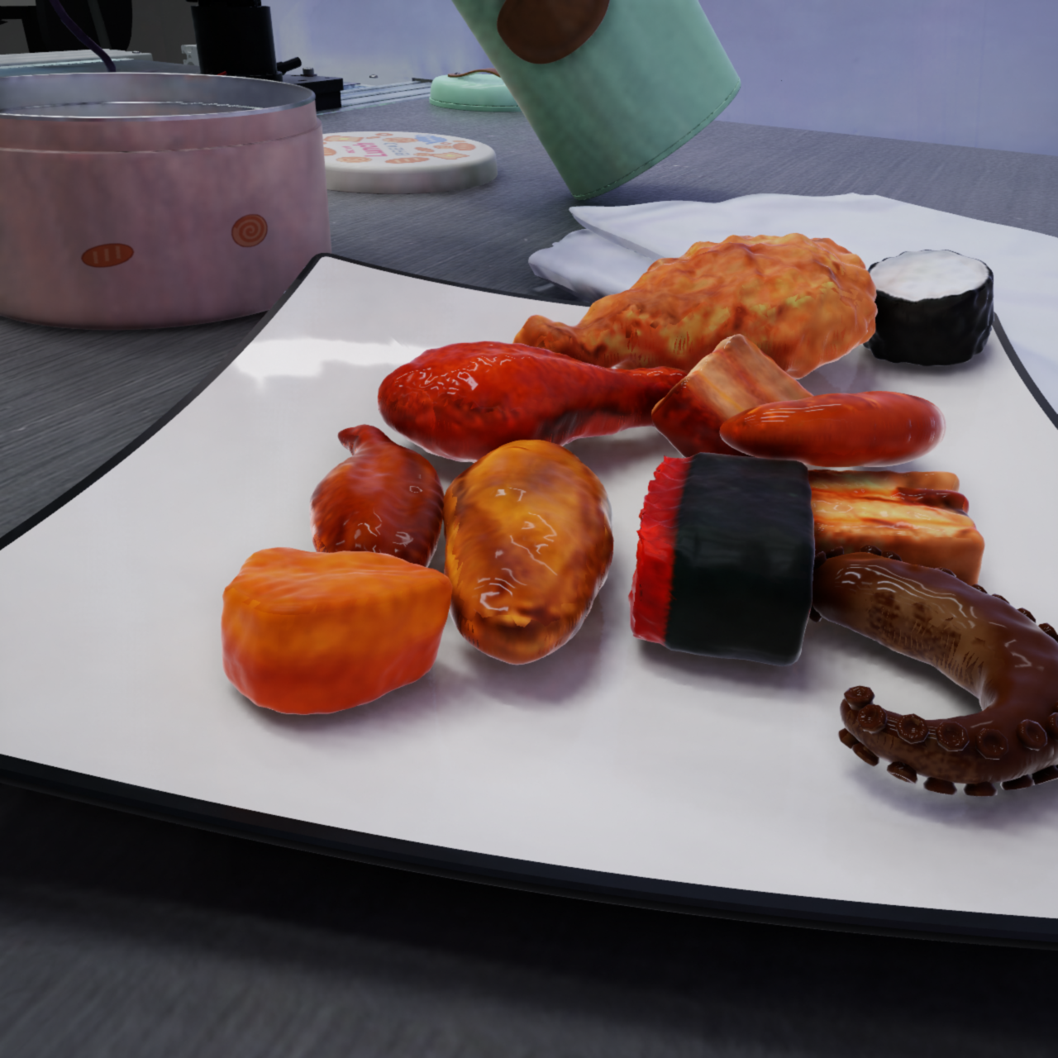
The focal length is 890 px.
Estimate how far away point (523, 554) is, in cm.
14.6
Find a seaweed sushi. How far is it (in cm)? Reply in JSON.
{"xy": [708, 507], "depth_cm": 15.1}
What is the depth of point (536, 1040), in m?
0.106
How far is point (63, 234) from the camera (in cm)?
28.4
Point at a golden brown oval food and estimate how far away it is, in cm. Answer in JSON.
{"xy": [504, 588], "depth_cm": 13.8}
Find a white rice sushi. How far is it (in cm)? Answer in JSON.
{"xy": [949, 308], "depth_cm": 23.6}
